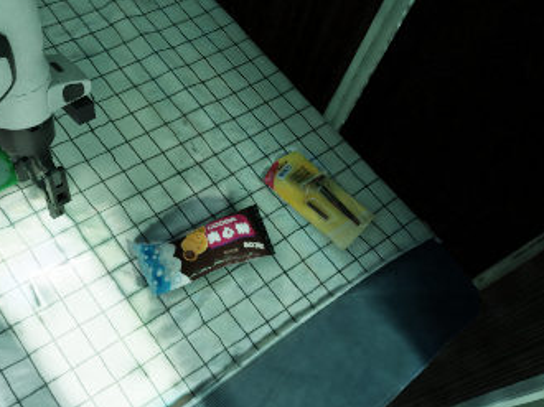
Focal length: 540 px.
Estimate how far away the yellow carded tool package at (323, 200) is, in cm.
92.8
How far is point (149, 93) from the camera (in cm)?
95.6
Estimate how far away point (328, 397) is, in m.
0.778
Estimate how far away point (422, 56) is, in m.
0.915
